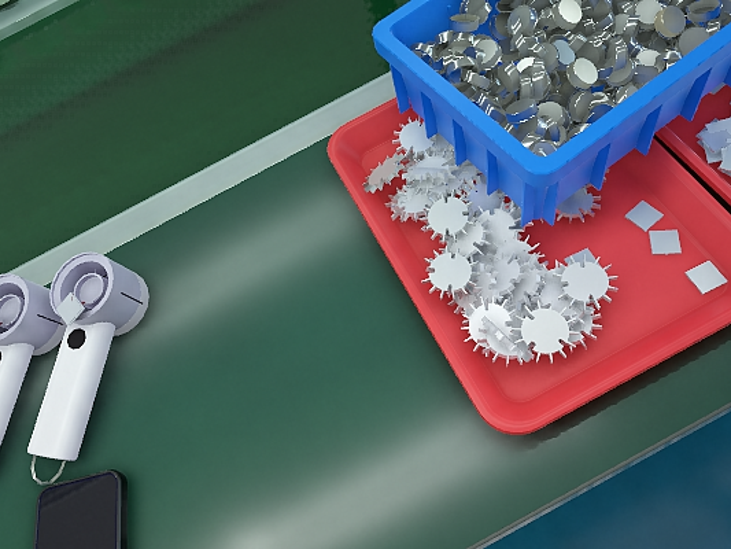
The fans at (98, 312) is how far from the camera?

Roughly 52.1cm

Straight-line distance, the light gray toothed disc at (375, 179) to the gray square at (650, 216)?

Roughly 23.4cm

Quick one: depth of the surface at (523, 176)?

Roughly 42.3cm

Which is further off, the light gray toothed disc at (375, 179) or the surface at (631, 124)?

The light gray toothed disc at (375, 179)

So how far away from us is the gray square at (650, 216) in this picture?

Roughly 50.4cm

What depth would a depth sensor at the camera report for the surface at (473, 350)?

Roughly 46.8cm

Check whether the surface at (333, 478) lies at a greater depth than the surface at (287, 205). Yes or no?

No

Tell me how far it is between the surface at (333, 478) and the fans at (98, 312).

Roughly 24.2cm

